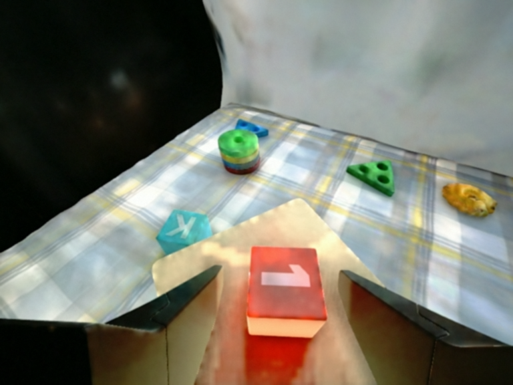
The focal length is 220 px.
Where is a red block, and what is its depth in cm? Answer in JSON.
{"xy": [296, 294], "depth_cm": 8.5}
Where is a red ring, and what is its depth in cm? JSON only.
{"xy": [252, 169], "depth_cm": 24.9}
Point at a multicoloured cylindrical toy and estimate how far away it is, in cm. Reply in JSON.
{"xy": [240, 160], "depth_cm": 23.5}
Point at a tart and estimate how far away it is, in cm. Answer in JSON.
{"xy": [471, 200], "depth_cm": 20.9}
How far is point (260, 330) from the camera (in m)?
0.094
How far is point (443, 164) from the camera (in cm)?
26.2
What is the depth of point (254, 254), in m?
0.096
